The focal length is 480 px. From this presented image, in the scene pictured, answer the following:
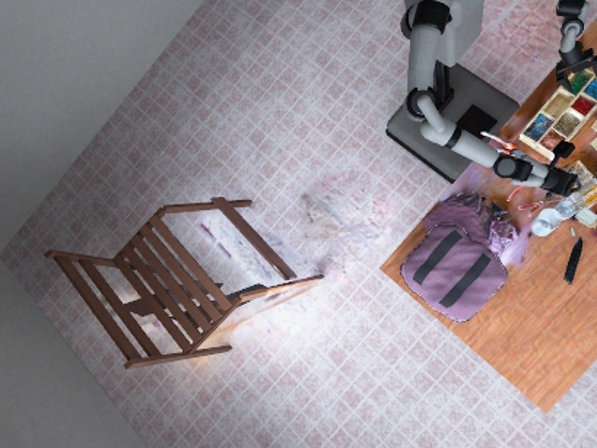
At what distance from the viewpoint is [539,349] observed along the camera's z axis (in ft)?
5.033

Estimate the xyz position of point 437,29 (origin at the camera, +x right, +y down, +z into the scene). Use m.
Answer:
(0.361, -0.504, 1.237)

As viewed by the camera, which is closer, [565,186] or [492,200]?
[565,186]

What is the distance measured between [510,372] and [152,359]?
137.0 centimetres

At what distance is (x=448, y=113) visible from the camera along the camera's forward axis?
2332 mm

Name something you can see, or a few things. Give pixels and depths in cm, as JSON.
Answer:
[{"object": "wooden chair", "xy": [190, 286], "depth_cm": 226.3}, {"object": "wooden compartment box", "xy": [551, 108], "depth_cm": 164.4}, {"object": "purple fabric rucksack", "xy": [457, 273], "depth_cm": 151.8}]

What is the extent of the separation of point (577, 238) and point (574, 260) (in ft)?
0.249

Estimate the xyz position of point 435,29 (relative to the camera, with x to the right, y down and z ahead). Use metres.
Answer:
(0.356, -0.503, 1.235)

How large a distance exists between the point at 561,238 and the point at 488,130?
0.840 metres

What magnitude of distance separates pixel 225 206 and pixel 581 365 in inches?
70.30

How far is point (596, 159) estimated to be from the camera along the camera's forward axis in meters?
1.583

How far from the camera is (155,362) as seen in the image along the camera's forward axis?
6.586 ft

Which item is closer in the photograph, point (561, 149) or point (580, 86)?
point (561, 149)

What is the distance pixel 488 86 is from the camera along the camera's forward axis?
229.7cm

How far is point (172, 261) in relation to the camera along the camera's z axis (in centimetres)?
231.5

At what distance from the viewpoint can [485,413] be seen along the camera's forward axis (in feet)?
7.290

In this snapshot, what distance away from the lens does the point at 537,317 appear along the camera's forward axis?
5.093 ft

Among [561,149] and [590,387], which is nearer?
[561,149]
